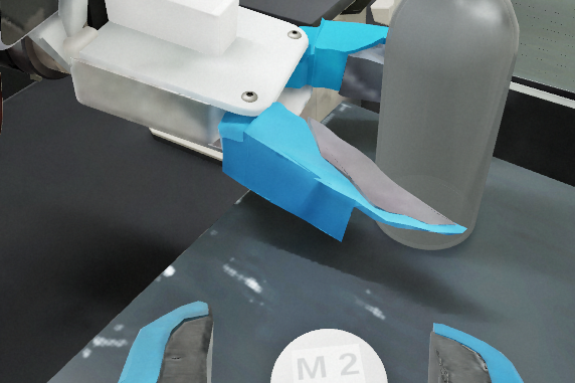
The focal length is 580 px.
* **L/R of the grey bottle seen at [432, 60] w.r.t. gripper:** Right.
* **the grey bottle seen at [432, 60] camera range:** 21.1 centimeters.
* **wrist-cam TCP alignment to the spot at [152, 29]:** Left by 8.2 centimeters, then up by 10.5 centimeters.
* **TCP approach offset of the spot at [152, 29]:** 10.0 centimeters.
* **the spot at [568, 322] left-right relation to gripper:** Right.
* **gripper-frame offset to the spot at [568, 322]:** Right by 10.3 centimeters, then down by 1.7 centimeters, then forward by 4.8 centimeters.
